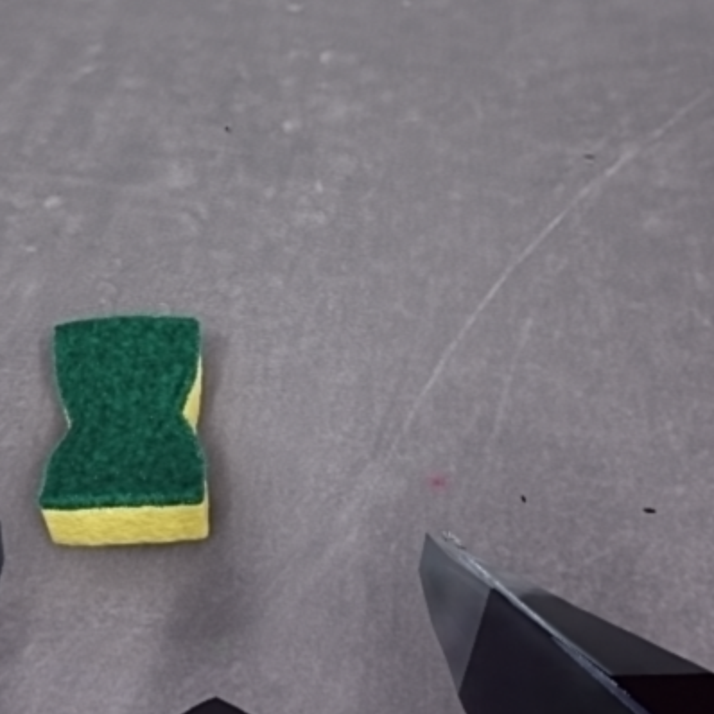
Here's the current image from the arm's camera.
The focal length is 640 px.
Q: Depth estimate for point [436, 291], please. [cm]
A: That's 35.8 cm.
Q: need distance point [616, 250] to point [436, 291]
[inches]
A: 4.2 in or so.
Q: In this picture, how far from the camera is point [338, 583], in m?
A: It's about 0.244 m away.
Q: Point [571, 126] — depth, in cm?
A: Maybe 46.6 cm.
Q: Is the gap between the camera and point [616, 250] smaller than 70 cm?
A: yes
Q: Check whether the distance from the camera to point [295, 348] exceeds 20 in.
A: no
